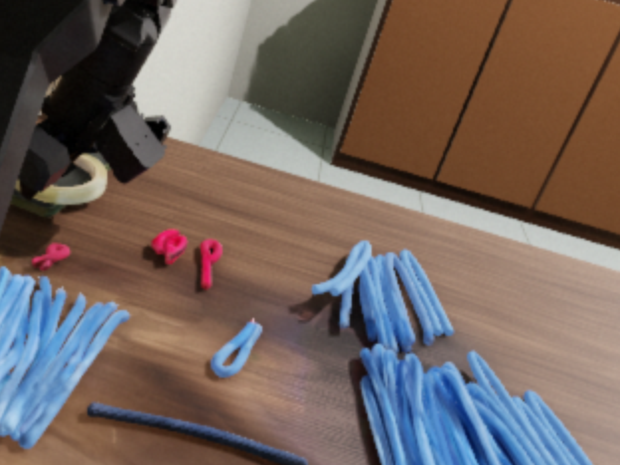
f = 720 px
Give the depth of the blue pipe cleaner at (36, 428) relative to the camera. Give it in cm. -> 45.2 centimetres
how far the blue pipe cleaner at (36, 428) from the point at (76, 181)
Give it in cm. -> 33.1 centimetres
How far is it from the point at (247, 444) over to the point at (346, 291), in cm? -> 22.7 centimetres
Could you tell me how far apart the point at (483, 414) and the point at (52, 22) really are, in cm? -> 43.6 centimetres
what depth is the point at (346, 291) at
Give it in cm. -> 69.4 centimetres
